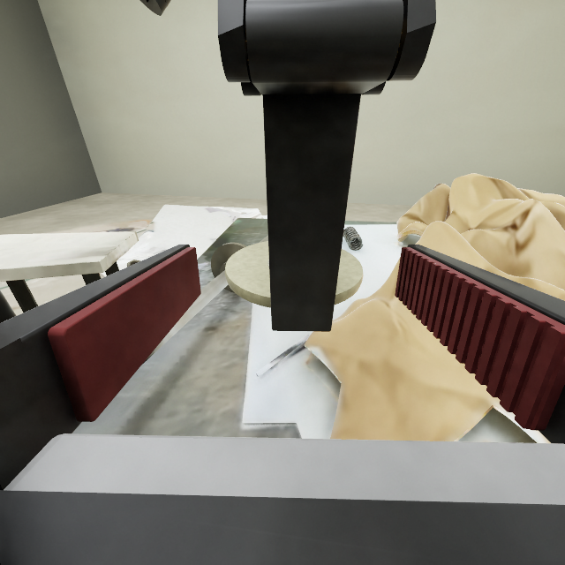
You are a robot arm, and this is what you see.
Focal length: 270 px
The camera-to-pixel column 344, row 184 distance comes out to 7.3 centimetres.
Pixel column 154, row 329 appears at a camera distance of 7.8 centimetres.
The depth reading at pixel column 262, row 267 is 12.8 centimetres.
